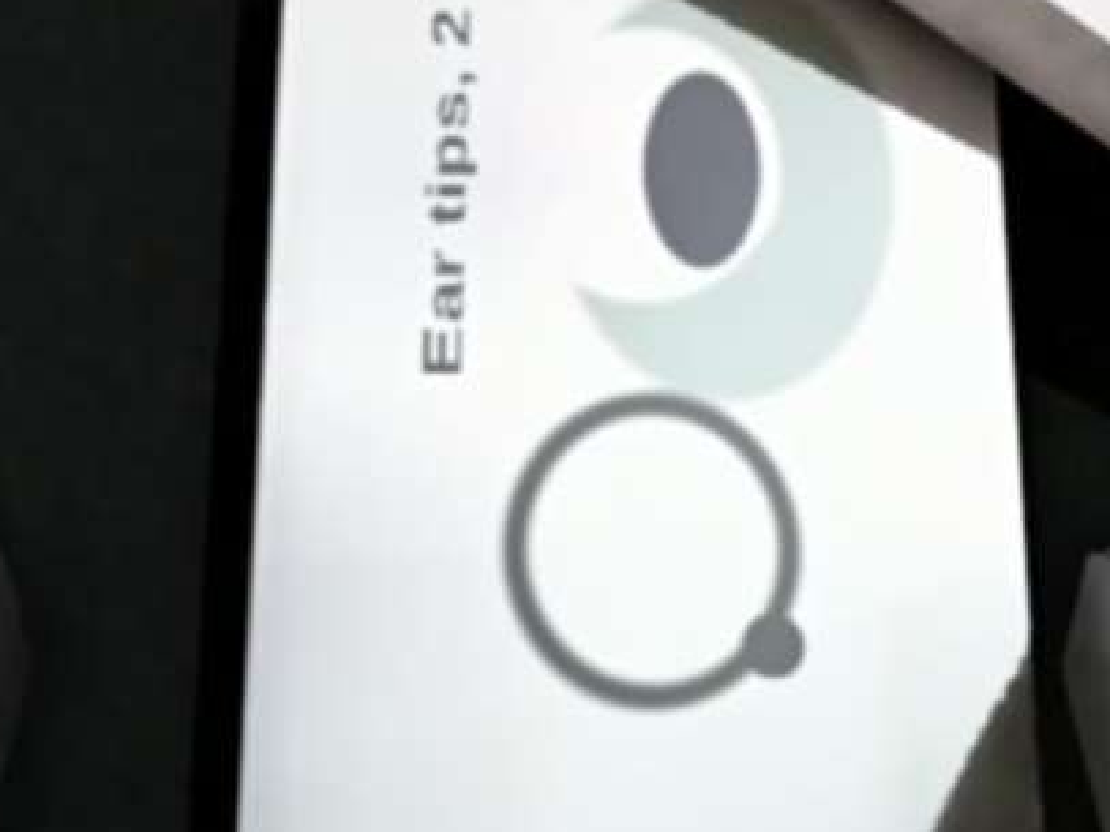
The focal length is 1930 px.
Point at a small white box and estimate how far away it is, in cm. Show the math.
Location: (631, 323)
Edge pixels: (267, 299), (1008, 306)
Apparent span = sqrt((1008 - 267)^2 + (306 - 299)^2) = 741 px
Physical span ≈ 4.9 cm
Depth = focal length * physical span / apparent span = 1930 * 4.9 / 741 = 12.8 cm
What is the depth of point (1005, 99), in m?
0.147
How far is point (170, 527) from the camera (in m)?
0.138
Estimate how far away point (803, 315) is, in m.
0.126
